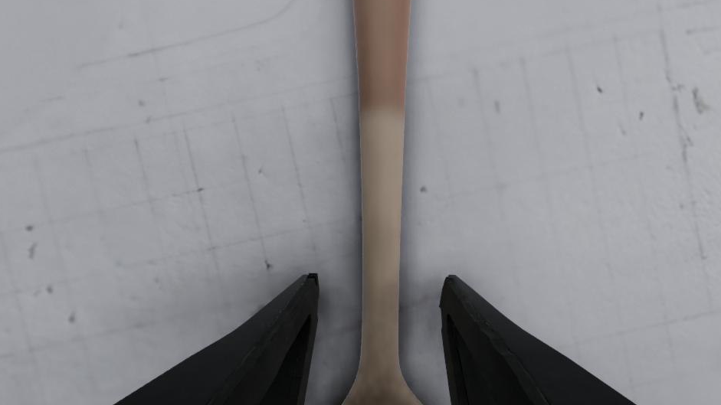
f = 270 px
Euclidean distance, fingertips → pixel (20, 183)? 145 millimetres
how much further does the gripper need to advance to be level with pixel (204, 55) 52 millimetres
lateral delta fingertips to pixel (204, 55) left by 68 millimetres
